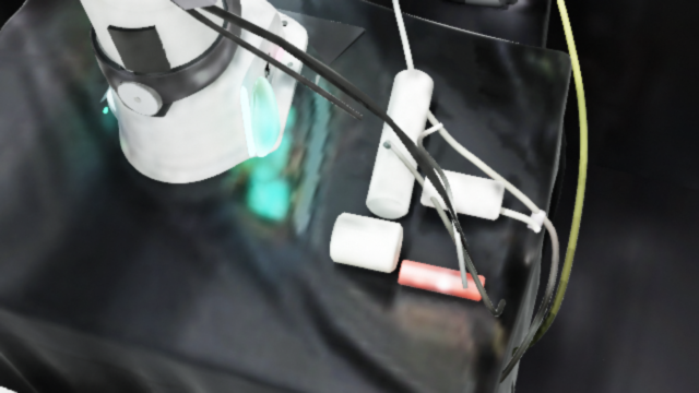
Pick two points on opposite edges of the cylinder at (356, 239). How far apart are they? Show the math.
Actual span ≈ 6.1 cm
Edge pixels: (332, 235), (400, 249)
Span in pixels = √((400 - 332)² + (249 - 235)²) = 69 px
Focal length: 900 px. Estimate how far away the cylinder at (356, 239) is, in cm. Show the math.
Distance from the camera = focal length · actual span / span in pixels = 900 · 6.1 / 69 = 79.6 cm
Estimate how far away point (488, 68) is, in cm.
90.8
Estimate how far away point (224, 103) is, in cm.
78.4
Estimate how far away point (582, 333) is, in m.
1.580
